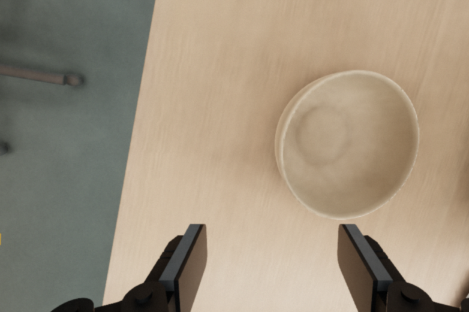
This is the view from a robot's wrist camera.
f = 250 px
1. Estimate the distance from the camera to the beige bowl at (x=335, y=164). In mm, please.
209 millimetres
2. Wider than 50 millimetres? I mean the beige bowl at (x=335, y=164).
Yes
